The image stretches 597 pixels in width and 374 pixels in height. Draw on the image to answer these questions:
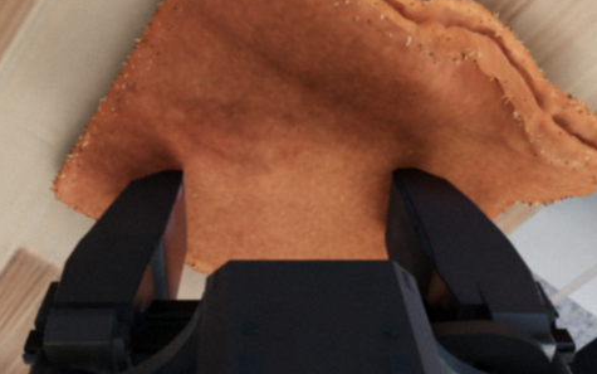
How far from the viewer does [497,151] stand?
13.9 centimetres

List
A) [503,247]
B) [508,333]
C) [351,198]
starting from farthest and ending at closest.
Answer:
[351,198] → [503,247] → [508,333]

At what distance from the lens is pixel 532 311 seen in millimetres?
106

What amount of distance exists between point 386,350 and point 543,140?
0.240 ft

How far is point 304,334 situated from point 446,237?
0.059m

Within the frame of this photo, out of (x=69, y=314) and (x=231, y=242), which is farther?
(x=231, y=242)

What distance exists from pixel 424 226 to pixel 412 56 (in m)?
0.035

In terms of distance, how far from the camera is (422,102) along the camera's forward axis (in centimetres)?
12.4

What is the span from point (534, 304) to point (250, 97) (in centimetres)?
7.0

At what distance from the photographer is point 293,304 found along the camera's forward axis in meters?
0.074

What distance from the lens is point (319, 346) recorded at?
0.225 ft

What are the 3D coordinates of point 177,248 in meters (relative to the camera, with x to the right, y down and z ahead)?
(-0.028, 0.014, 0.137)

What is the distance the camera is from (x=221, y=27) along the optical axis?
122 mm

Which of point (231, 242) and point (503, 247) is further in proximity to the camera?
point (231, 242)

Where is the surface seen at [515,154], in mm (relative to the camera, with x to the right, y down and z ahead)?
(48, -8, 134)

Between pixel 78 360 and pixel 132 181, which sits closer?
pixel 78 360

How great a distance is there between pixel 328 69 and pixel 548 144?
0.047m

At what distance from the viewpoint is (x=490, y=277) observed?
11.3 cm

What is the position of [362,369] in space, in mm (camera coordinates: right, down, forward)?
(7, 19, 67)

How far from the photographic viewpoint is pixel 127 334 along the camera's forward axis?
105mm

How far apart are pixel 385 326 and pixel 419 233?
54 millimetres

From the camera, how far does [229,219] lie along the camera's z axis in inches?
6.10

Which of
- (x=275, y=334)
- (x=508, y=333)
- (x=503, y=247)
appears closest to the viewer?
(x=275, y=334)
